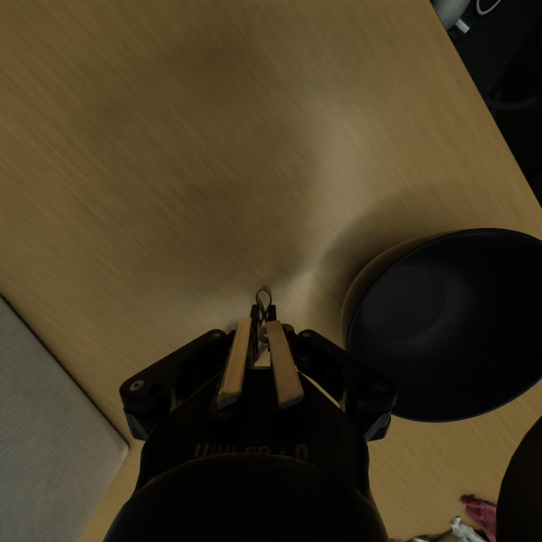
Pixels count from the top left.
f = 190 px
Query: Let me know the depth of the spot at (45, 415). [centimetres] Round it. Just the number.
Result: 21
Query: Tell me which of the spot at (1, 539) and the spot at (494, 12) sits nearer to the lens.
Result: spot at (1, 539)
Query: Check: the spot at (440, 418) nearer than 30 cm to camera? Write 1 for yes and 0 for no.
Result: 1
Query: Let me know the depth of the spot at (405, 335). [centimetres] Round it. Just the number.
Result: 22
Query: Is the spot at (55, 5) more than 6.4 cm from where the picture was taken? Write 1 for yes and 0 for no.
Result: 1
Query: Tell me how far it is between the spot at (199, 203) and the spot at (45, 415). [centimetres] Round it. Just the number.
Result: 29
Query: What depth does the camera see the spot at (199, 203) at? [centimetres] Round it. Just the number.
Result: 19
